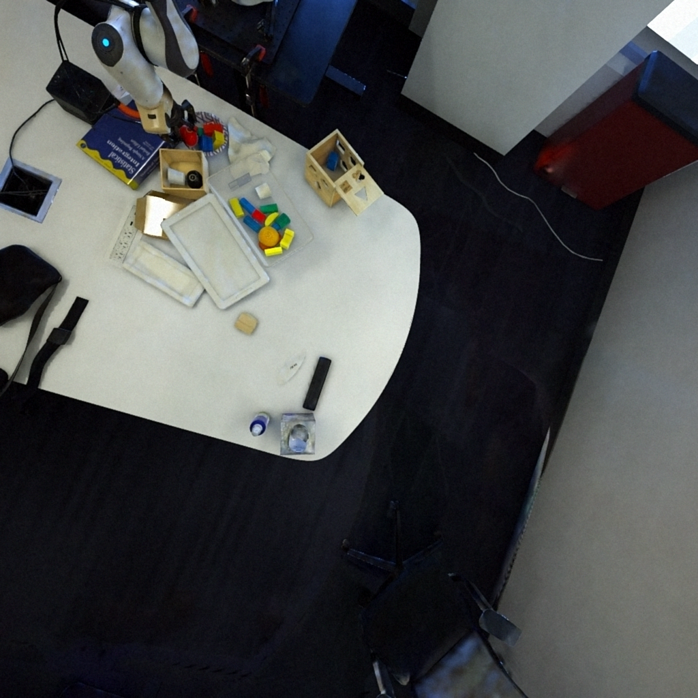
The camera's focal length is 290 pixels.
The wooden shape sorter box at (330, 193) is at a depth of 1012 mm.
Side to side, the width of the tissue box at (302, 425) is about 113 mm.
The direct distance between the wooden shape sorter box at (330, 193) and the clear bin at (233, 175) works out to 328 mm.
